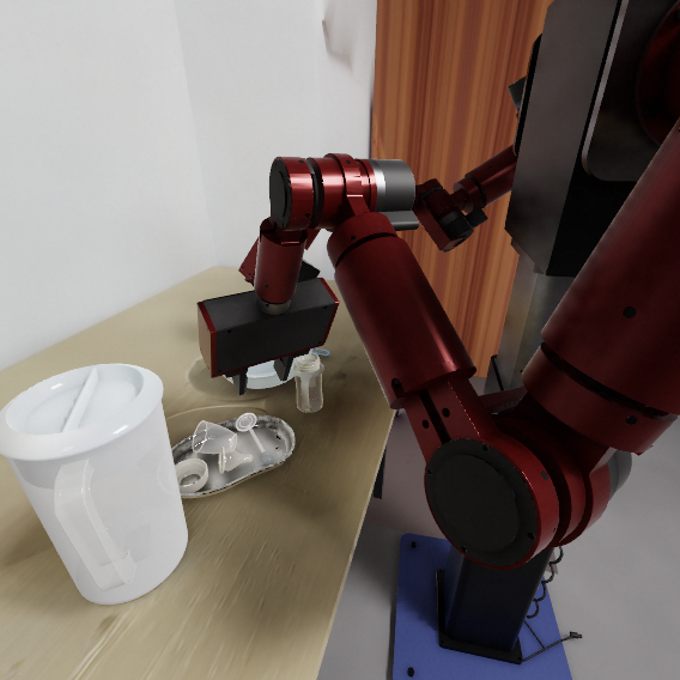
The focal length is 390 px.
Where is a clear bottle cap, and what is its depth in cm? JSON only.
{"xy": [205, 439], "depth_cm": 56.0}
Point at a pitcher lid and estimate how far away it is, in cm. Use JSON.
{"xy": [25, 424], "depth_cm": 33.1}
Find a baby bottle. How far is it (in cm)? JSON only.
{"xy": [314, 371], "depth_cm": 63.5}
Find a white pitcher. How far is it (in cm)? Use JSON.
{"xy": [113, 544], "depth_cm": 32.5}
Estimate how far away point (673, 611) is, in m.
1.079
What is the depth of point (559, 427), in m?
0.239
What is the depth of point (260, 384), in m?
0.695
